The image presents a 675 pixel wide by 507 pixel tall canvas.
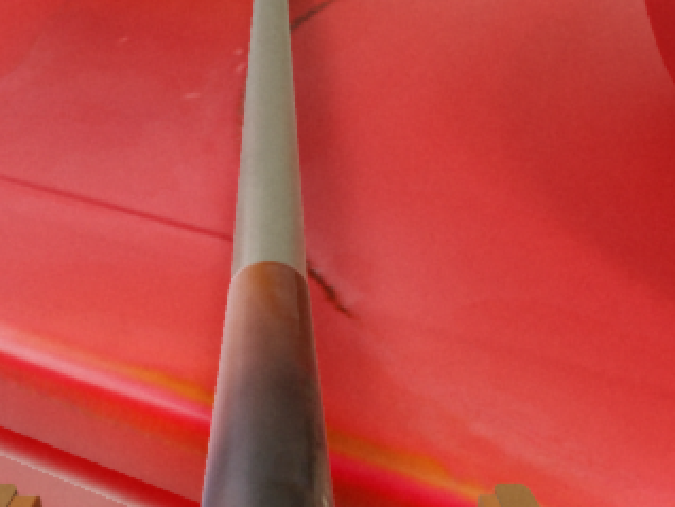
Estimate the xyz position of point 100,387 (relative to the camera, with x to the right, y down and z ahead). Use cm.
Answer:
(-6.9, 3.9, 18.8)

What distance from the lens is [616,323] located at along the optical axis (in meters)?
0.213

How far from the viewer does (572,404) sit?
0.191m

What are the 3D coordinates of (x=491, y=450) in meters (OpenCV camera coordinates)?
(0.040, 0.052, 0.177)

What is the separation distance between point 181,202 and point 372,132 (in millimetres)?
91

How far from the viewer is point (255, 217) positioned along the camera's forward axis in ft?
0.658

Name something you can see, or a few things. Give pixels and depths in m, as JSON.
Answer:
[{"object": "long ladle", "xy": [264, 493], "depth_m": 0.129}]

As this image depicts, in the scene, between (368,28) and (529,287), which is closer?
(529,287)

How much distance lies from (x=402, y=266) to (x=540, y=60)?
17.8 centimetres

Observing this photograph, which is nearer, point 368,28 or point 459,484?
point 459,484

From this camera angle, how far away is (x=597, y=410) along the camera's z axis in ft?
0.623

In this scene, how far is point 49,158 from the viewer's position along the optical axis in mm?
266

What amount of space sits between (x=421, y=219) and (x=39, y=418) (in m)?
0.148

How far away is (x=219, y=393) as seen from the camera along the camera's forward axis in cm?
15.6

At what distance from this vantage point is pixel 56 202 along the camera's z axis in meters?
0.244

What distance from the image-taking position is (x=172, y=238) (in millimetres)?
232

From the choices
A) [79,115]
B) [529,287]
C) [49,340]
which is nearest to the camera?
[49,340]

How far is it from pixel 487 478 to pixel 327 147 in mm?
156
